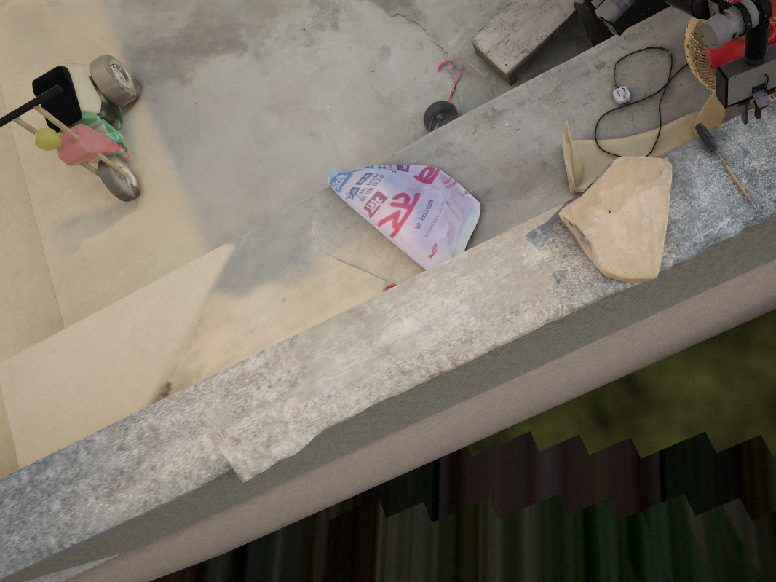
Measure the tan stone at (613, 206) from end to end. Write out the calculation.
Physical span: about 28.6 cm
Opposite edges: (607, 276), (619, 157)
Apparent span = sqrt((619 - 607)^2 + (276 - 157)^2) = 120 px
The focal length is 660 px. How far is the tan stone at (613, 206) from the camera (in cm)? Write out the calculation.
Depth = focal length * physical span / apparent span = 660 * 28.6 / 120 = 157.3 cm
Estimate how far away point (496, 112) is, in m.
2.118
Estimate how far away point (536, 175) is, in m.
2.050
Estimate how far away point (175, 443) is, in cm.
176.4
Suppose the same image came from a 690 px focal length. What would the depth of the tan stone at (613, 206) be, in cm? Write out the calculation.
Depth = focal length * physical span / apparent span = 690 * 28.6 / 120 = 164.4 cm
